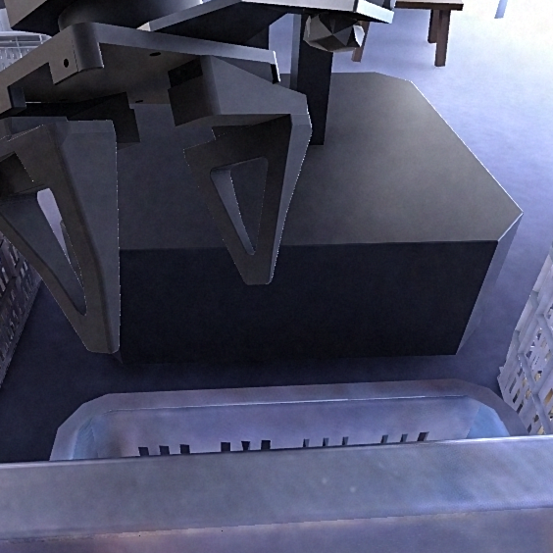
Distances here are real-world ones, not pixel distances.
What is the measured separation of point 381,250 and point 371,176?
16.1 centimetres

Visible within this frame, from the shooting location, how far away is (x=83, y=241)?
14.8 centimetres

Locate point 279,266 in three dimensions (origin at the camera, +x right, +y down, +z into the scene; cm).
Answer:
(0.3, -1.5, 62.9)

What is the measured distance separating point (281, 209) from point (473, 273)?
0.500 meters

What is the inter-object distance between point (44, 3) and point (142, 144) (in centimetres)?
66.0

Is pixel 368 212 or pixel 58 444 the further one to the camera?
pixel 368 212

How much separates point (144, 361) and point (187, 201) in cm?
23.8

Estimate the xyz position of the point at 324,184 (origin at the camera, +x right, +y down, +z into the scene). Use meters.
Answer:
(0.067, -0.133, 0.719)

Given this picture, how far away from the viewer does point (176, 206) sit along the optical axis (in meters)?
0.664

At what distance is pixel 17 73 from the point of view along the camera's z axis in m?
0.156

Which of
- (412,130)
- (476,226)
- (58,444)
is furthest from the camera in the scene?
(412,130)

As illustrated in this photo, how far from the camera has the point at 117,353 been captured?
0.720 meters

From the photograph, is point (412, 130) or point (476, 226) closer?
point (476, 226)

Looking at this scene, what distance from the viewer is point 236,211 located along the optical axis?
25.2 centimetres

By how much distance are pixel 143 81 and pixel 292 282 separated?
18.48 inches

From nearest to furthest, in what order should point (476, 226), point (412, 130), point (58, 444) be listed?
point (58, 444) < point (476, 226) < point (412, 130)

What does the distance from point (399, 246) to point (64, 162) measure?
53.5 cm

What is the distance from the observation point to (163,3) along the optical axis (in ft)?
0.548

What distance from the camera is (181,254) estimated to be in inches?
23.72

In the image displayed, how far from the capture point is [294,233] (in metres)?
0.628

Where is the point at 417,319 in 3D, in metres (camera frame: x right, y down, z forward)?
(0.190, 0.055, 0.714)

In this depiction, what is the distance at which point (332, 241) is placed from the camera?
24.39 inches
